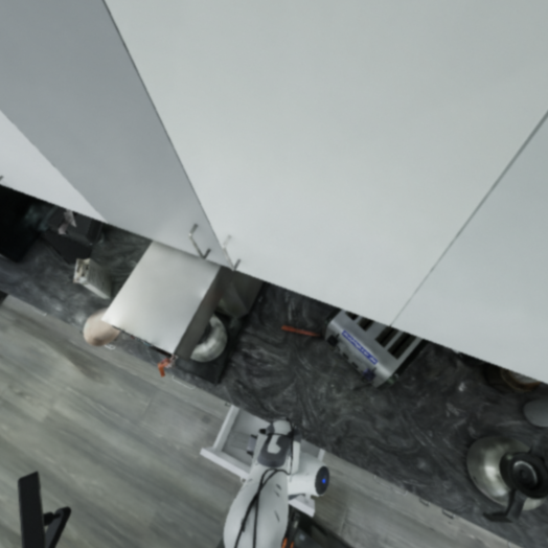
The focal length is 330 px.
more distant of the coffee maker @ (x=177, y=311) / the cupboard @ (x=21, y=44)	the coffee maker
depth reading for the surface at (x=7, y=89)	51.4 centimeters
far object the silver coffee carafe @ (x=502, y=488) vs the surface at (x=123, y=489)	the surface at (x=123, y=489)
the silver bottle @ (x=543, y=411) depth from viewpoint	93.6 centimeters
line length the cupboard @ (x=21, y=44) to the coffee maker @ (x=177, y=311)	56.0 centimeters
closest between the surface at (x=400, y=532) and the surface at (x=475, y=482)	the surface at (x=475, y=482)
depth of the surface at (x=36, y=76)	45.4 centimeters
